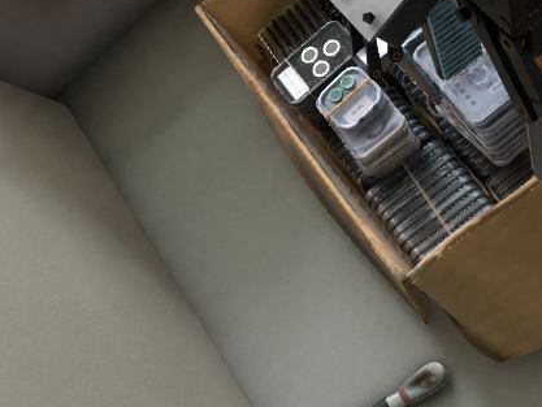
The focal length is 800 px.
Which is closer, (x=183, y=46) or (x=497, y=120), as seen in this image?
(x=497, y=120)

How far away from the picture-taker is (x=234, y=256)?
2.775 ft

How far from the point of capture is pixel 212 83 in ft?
3.08

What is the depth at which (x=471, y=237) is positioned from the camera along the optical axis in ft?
1.98

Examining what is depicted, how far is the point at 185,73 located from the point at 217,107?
7.2 cm

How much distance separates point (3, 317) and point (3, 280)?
0.145ft

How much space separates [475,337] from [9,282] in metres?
0.38

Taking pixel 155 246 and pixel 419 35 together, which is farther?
pixel 155 246

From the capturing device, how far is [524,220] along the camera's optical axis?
0.60 m

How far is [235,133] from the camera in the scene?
899 millimetres

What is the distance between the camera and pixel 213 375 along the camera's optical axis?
75.6 cm

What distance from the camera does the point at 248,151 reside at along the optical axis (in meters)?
0.88

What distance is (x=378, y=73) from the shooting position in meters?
0.60

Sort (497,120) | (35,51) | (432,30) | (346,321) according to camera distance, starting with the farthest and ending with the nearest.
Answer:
(35,51) > (346,321) > (497,120) > (432,30)

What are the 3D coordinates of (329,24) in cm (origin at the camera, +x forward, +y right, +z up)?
(76.0, 5.6, 16.9)

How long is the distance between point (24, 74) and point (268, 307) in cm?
43.4

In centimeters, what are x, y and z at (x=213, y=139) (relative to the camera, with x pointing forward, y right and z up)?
(91.0, -6.4, 7.1)

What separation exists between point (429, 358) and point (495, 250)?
0.15 meters

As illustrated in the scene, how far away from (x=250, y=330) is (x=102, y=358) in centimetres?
18.5

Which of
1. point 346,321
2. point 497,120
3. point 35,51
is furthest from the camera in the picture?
point 35,51

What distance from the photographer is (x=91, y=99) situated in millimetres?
1017

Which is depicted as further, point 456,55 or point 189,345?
point 189,345

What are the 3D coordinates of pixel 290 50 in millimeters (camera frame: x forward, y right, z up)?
(829, 20, 158)
